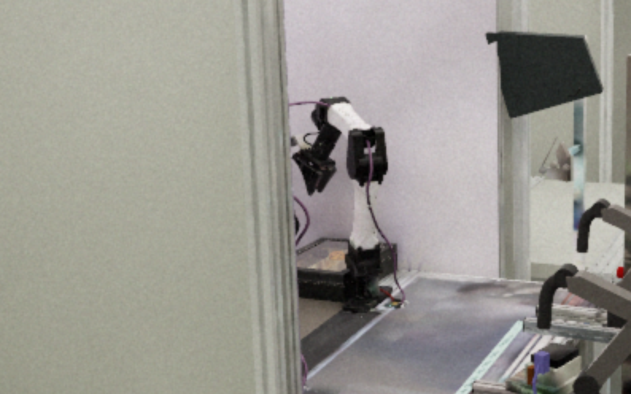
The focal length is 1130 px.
The straight-line distance between the surface at (380, 221) and the surface at (501, 132) is 0.45 meters.
The surface at (425, 150) lies at a distance from the surface at (280, 84) of about 1.33 meters.
From the viewpoint of this photo, the surface at (380, 221) is 3.32 meters away.
Seen from the camera, the surface at (501, 132) lies at a depth of 3.14 meters.
